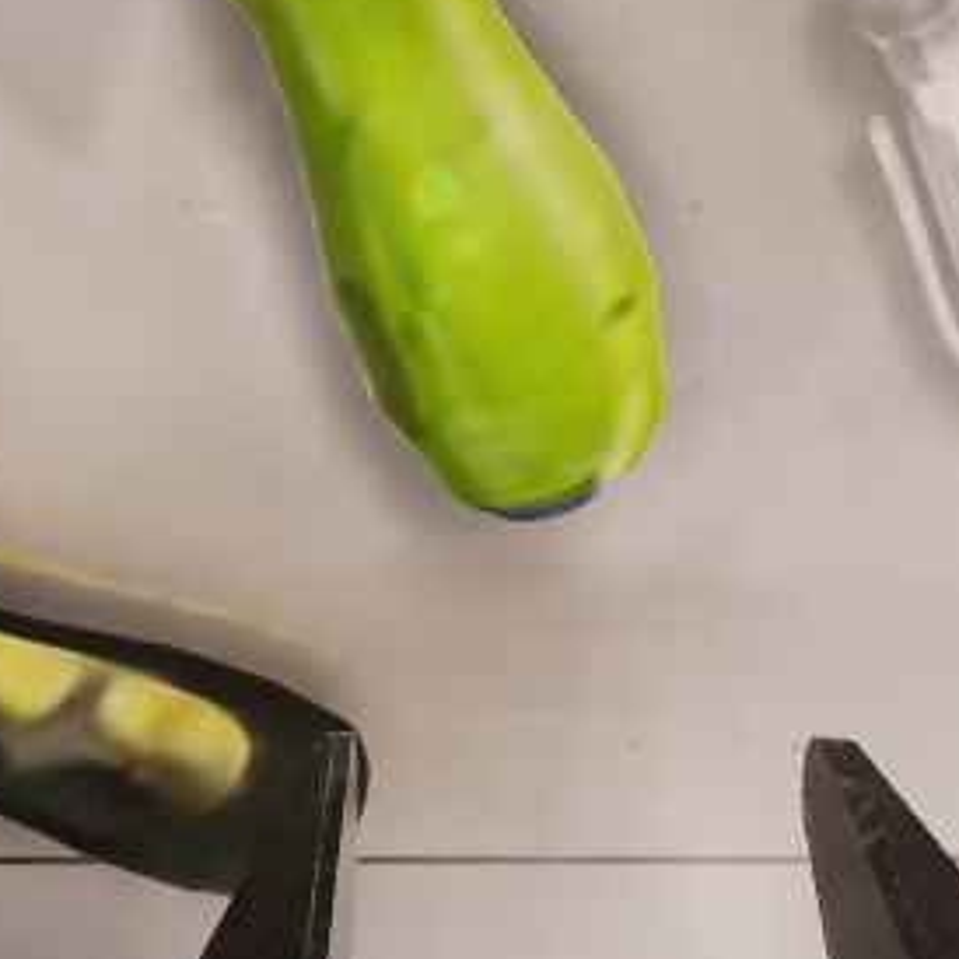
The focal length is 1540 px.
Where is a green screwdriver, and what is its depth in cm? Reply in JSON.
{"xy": [432, 124], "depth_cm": 17.4}
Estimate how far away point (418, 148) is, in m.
0.17
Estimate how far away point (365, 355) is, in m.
0.19
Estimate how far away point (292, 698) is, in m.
0.26
